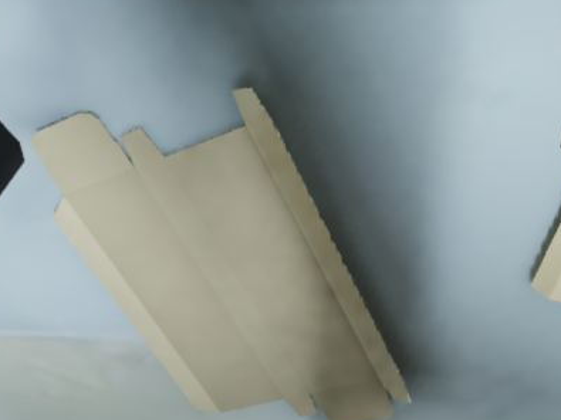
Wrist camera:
gripper advance to level with the beige cardboard blank seen at 206,304 ... 6.9 cm.
end effector to the spot at 416,12 axial ... 6.0 cm.
the spot at 416,12 offset left or right of the jaws ... Right by 3.1 cm.
end effector lateral offset to the beige cardboard blank seen at 206,304 ... Left by 2.6 cm.
the spot at 57,158 axial distance ahead of gripper ... 7.3 cm.
the spot at 57,158 left-right relation to gripper ... Left.
